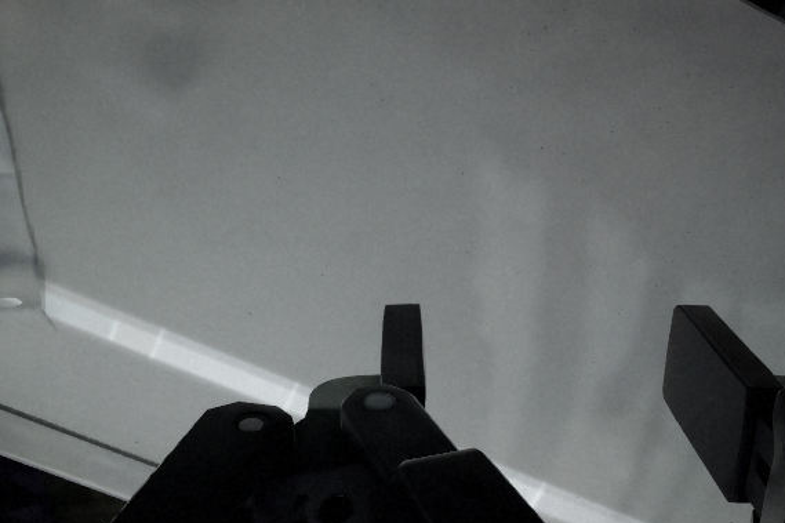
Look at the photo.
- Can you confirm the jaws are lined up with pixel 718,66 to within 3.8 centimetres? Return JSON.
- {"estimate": false}
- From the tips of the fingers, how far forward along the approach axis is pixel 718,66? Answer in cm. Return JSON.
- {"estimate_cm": 7.4}
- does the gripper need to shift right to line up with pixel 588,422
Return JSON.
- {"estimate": true}
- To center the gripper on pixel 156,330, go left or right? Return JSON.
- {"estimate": "left"}
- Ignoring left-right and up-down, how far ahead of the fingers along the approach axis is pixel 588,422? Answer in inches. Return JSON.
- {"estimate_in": 2.9}
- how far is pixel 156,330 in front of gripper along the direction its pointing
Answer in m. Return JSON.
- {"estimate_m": 0.076}
